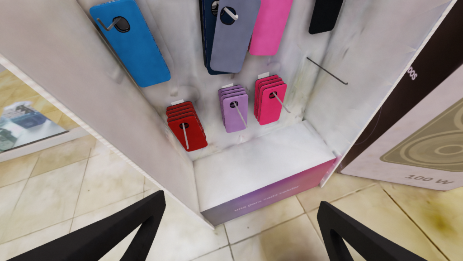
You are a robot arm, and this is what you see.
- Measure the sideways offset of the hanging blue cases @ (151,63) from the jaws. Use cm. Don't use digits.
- left nineteen centimetres
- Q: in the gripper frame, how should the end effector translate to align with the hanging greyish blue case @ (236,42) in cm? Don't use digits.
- left one centimetre, then up thirteen centimetres
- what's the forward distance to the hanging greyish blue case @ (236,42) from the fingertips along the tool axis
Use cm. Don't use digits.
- twenty-five centimetres
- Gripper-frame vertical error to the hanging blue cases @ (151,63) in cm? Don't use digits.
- up nine centimetres
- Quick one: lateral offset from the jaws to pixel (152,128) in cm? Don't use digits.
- left twenty-three centimetres
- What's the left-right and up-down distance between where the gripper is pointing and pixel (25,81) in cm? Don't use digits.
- left twenty-two centimetres, then up seven centimetres
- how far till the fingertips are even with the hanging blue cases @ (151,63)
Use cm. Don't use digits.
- twenty-eight centimetres
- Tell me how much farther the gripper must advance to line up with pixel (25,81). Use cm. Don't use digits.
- seven centimetres
